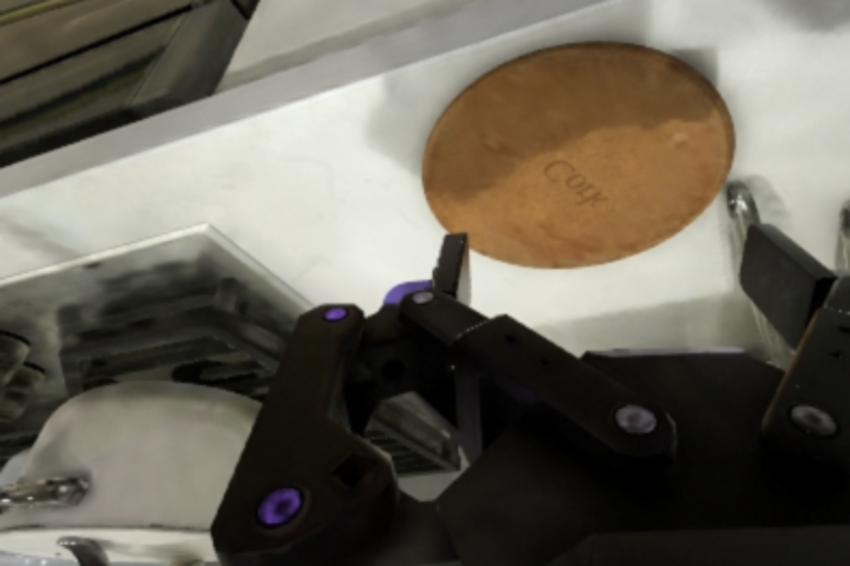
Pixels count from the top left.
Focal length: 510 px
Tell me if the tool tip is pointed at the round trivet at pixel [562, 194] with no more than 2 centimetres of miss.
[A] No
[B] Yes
[A]
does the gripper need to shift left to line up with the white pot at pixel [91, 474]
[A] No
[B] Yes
[B]
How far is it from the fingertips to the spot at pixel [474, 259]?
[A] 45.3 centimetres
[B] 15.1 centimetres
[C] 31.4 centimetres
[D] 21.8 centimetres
[D]
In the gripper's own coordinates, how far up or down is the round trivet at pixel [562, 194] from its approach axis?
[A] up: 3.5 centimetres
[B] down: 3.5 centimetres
[B]
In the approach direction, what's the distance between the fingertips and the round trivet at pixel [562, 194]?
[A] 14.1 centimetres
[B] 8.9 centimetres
[A]
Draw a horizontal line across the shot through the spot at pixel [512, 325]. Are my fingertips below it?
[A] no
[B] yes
[A]
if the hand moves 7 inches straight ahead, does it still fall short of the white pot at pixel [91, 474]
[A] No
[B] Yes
[A]
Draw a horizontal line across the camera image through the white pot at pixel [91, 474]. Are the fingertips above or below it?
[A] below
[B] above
[B]
